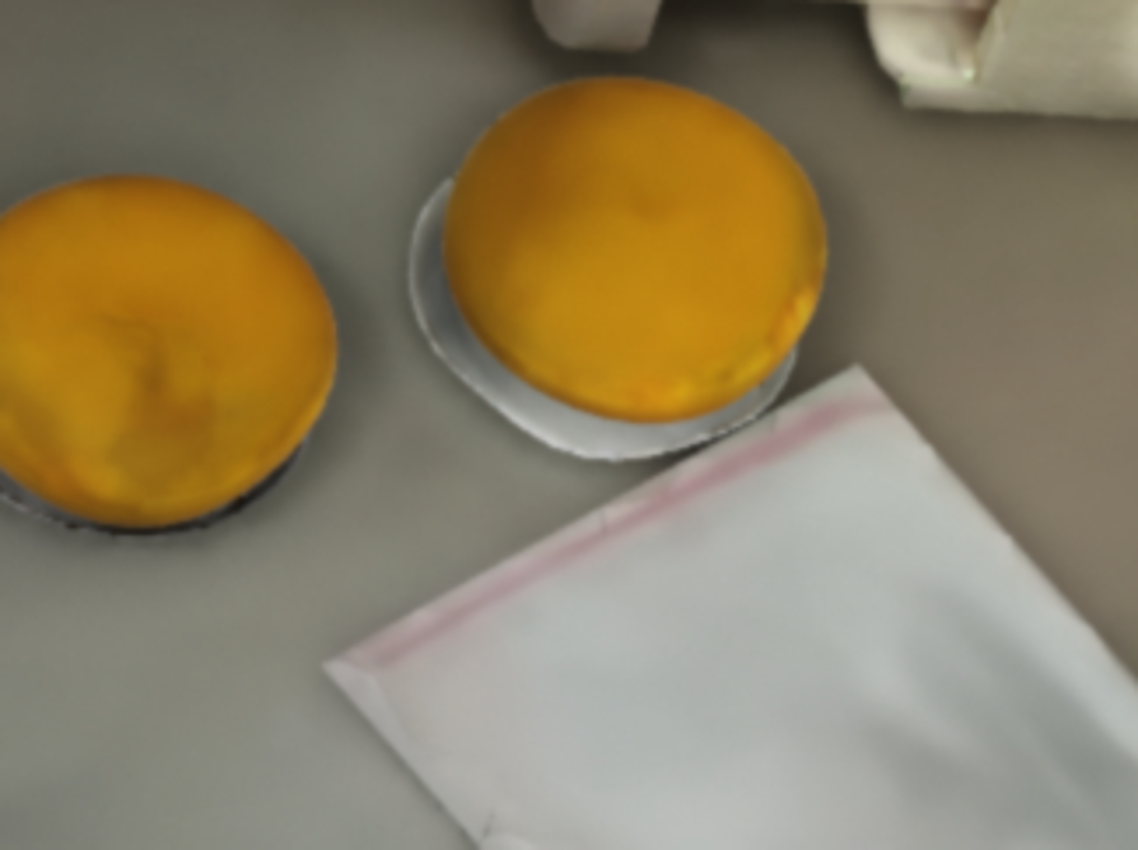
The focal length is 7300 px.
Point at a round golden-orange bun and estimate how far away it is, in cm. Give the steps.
Location: (57, 313)
Endpoints: (53, 520), (203, 189)
Span in pixels = sqrt((203 - 53)^2 + (520 - 189)^2) = 363 px
Real span ≈ 8.0 cm
Depth = focal length * real span / span in pixels = 7300 * 8.0 / 363 = 160.9 cm
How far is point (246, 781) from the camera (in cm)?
154.1
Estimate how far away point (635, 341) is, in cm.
159.5
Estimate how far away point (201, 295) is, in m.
1.58
